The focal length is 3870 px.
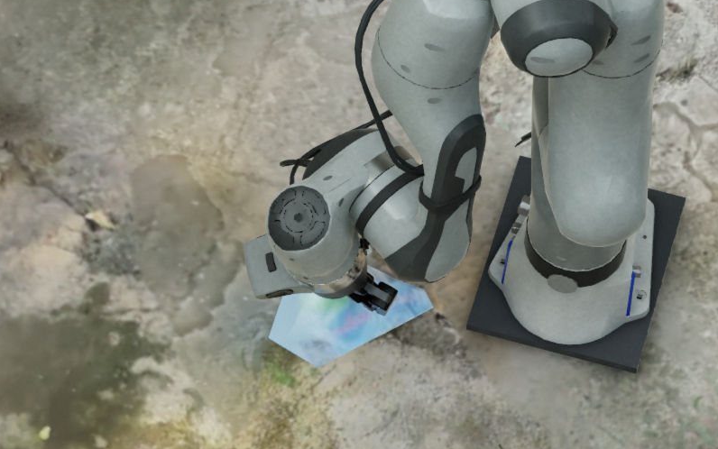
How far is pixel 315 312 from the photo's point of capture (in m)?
4.411

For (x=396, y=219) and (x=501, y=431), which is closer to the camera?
(x=396, y=219)

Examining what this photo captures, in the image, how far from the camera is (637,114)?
3994mm

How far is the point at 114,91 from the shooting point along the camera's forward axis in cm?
456.5

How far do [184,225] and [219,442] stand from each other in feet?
0.933

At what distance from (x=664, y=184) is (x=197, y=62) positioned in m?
0.572

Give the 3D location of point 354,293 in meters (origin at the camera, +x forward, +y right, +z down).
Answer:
(4.317, -0.005, 0.077)

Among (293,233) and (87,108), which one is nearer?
(293,233)

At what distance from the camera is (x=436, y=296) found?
14.519 feet

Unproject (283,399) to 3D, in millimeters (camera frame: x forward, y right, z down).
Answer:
(4356, -85, 198)

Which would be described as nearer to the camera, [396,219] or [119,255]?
[396,219]

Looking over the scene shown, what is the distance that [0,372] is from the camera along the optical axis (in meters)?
4.385

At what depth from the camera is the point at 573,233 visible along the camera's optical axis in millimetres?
4052

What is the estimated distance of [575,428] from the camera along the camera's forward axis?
14.235 ft

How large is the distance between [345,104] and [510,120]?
195 mm

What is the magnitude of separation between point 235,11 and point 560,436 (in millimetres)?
683

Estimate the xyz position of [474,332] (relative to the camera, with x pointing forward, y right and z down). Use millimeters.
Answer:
(4401, 132, 123)

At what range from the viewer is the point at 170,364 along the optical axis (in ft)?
14.380

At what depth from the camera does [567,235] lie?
406.5 cm

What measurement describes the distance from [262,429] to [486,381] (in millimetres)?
259

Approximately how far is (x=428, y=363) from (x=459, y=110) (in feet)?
1.740
